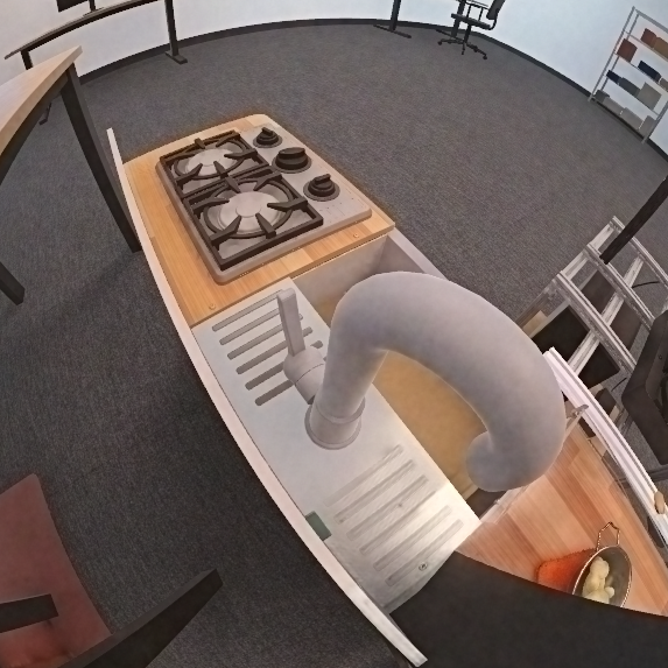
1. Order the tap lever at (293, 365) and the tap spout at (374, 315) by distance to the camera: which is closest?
the tap spout
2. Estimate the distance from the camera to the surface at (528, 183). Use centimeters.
roughly 141.6 cm
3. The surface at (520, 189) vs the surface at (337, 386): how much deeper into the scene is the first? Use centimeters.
roughly 120.9 cm
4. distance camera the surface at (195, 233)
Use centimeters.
roughly 36.2 cm
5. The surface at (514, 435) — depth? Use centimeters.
roughly 8.1 cm
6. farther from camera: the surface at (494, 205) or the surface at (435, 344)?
the surface at (494, 205)
